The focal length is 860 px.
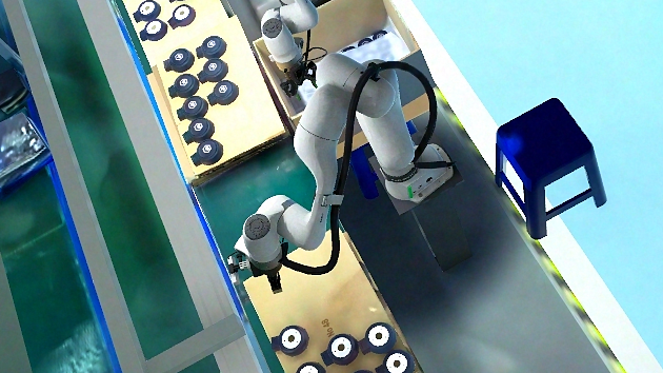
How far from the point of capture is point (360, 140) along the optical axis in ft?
10.620

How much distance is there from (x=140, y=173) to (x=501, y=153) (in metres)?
1.337

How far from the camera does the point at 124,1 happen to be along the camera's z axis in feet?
11.505

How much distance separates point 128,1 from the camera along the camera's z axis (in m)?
3.500

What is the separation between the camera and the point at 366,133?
8.185 feet

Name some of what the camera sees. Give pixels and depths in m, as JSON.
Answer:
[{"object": "blue stool", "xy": [558, 152], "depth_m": 3.035}]

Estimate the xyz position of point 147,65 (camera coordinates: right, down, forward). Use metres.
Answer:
(-0.706, -0.463, 3.331)

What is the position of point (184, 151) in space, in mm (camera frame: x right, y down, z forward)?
(-519, -125, 3057)

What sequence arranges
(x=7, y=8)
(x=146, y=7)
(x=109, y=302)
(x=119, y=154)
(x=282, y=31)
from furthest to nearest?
(x=146, y=7) → (x=119, y=154) → (x=282, y=31) → (x=7, y=8) → (x=109, y=302)

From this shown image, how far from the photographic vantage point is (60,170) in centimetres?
190.1

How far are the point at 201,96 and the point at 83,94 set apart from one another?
58.9 cm

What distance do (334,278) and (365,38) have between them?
1120 mm

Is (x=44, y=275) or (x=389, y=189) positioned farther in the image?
(x=44, y=275)

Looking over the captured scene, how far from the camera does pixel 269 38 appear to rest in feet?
8.950

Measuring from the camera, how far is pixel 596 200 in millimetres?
3314

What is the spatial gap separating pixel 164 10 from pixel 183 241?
184.6 cm

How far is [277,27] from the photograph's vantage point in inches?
107.30
